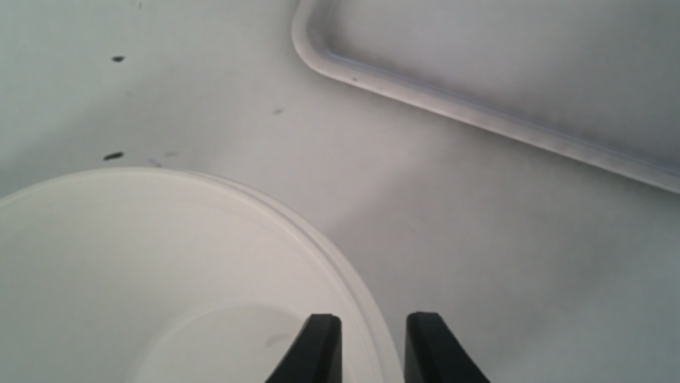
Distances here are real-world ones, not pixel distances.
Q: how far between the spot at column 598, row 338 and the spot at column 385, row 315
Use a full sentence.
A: distance from the spot at column 598, row 338 to the spot at column 385, row 315 is roughly 9.3 cm
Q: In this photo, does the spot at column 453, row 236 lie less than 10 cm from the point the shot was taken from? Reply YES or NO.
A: NO.
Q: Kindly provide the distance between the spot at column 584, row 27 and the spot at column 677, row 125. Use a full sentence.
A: The real-world distance between the spot at column 584, row 27 and the spot at column 677, row 125 is approximately 6.6 cm.
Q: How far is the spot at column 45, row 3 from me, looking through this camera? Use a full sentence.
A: Along the camera's viewing axis, the spot at column 45, row 3 is 33.6 cm out.
